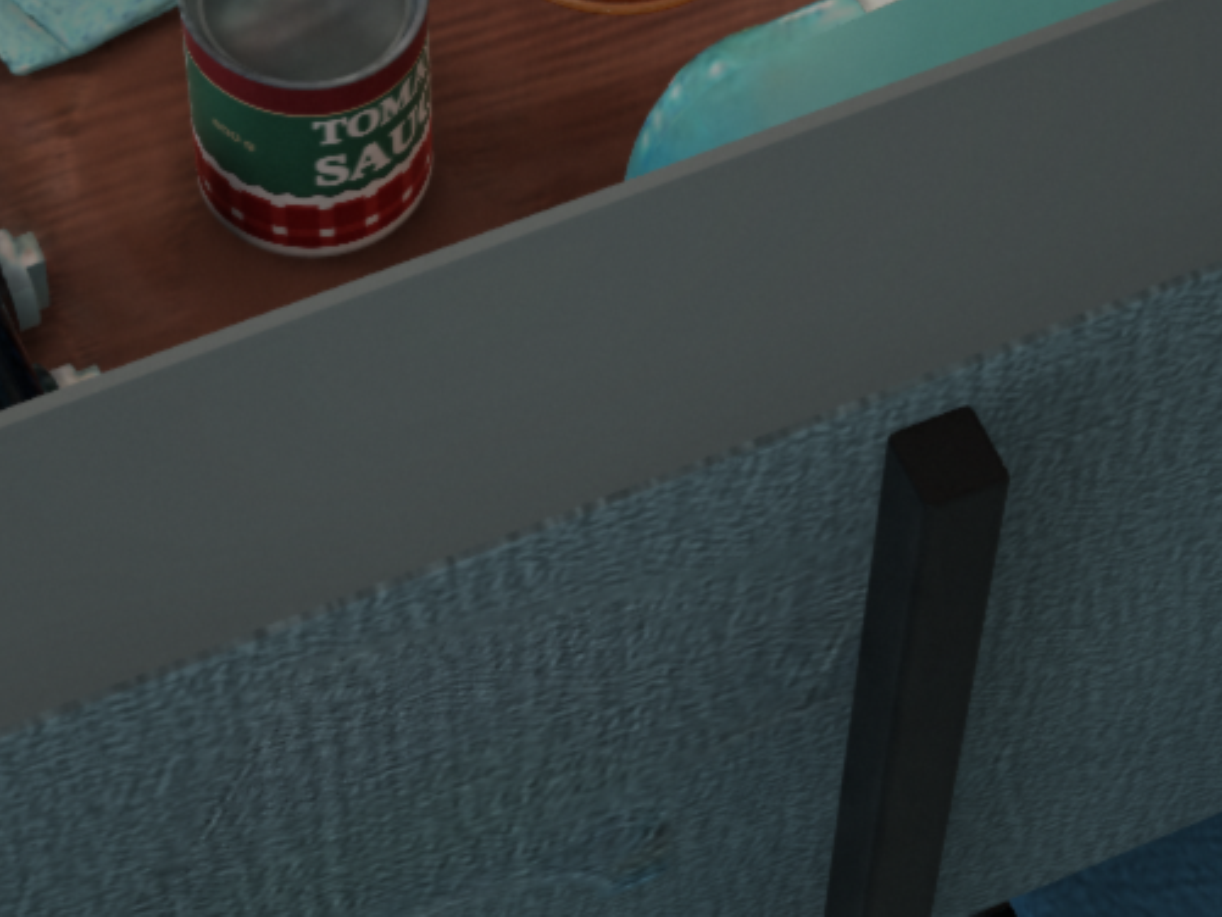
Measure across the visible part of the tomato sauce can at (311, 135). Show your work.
Physical size: about 6.6 cm
Edge pixels: (193, 140), (431, 130)
Apparent size = sqrt((431 - 193)^2 + (140 - 130)^2) = 238 px
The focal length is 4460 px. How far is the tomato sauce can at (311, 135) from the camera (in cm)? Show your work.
Distance = focal length * physical size / apparent size = 4460 * 6.6 / 238 = 123.7 cm
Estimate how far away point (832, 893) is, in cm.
120.3
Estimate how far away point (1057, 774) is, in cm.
121.4
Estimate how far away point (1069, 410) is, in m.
1.041
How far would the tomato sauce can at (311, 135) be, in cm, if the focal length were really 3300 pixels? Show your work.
Distance = focal length * physical size / apparent size = 3300 * 6.6 / 238 = 91.5 cm
